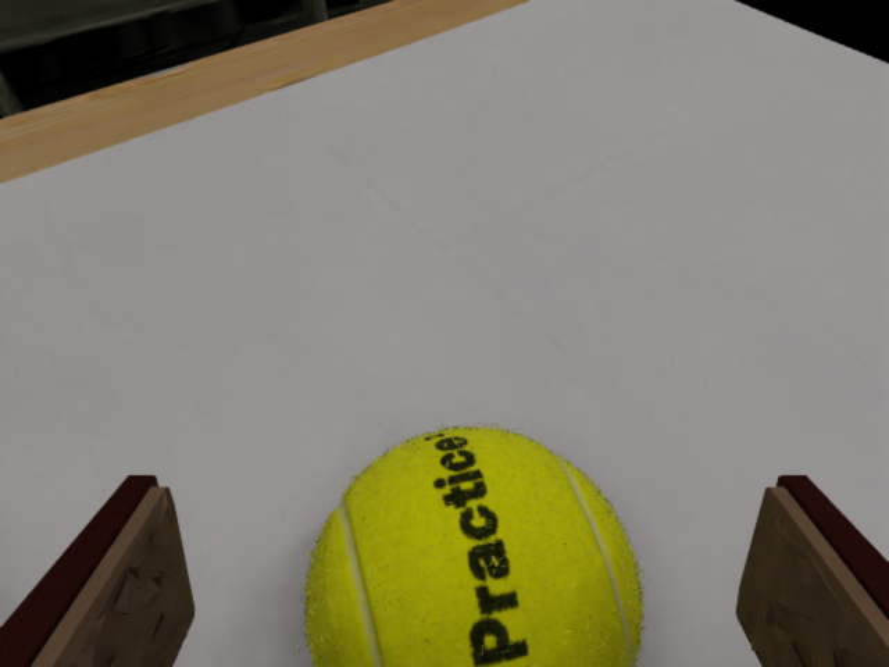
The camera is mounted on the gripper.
In image space, the end effector points at the spot at pixel (x=718, y=136) after moving up.
From where the picture was taken, the spot at pixel (x=304, y=500) is about 18 centimeters away.
I need to move sideways to line up with the spot at pixel (x=718, y=136), and the move is 13 centimeters right.
